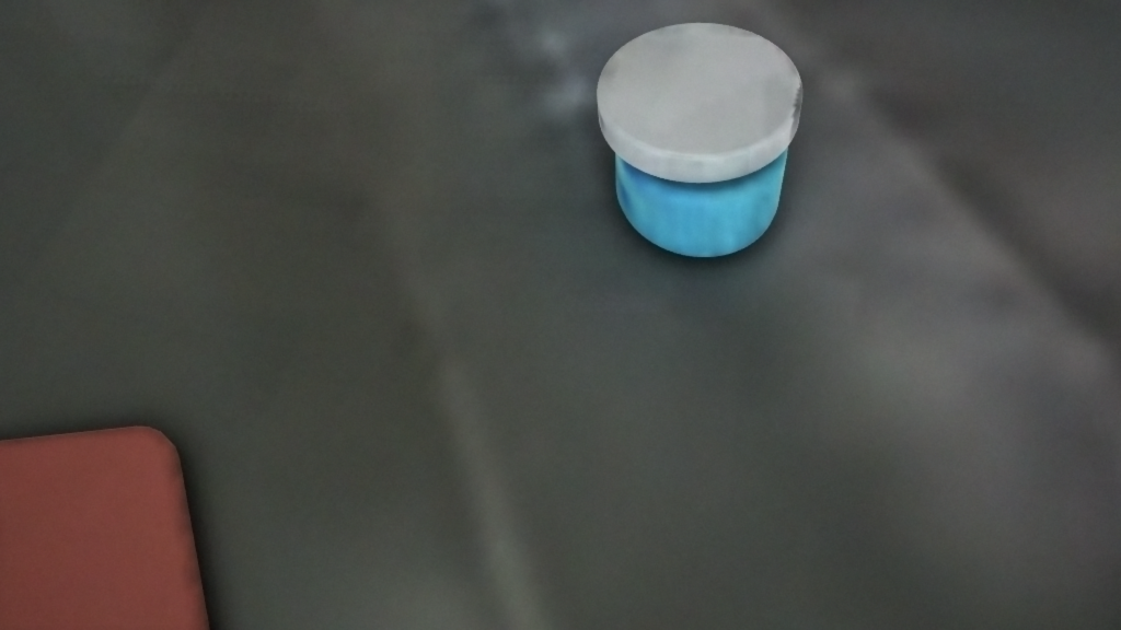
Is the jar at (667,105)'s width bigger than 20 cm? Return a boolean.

False

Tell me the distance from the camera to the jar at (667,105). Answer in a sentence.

The jar at (667,105) sits about 36.6 cm away.

